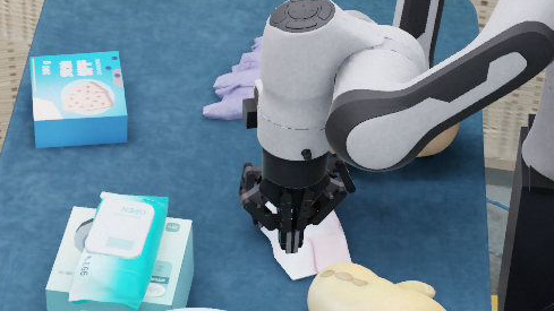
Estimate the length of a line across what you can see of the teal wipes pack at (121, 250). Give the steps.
True size ~ 9.4 cm
Opposite edges: (85, 241), (156, 259)
Apparent size = sqrt((156 - 85)**2 + (259 - 241)**2) = 73 px
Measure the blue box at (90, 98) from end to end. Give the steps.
True size ~ 13.7 cm
Opposite edges: (33, 102), (124, 96)
Apparent size = sqrt((124 - 33)**2 + (102 - 96)**2) = 91 px
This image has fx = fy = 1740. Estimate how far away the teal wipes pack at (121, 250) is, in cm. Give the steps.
Distance = focal length * true size / apparent size = 1740 * 9.4 / 73 = 224.1 cm
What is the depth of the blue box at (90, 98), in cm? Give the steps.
Distance = focal length * true size / apparent size = 1740 * 13.7 / 91 = 262.0 cm
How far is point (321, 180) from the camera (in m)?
2.000
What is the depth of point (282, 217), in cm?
201.7
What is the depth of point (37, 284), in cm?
234.4
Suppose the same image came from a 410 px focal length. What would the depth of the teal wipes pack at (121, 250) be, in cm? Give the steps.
Distance = focal length * true size / apparent size = 410 * 9.4 / 73 = 52.8 cm
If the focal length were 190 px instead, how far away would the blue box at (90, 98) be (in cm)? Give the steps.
Distance = focal length * true size / apparent size = 190 * 13.7 / 91 = 28.6 cm
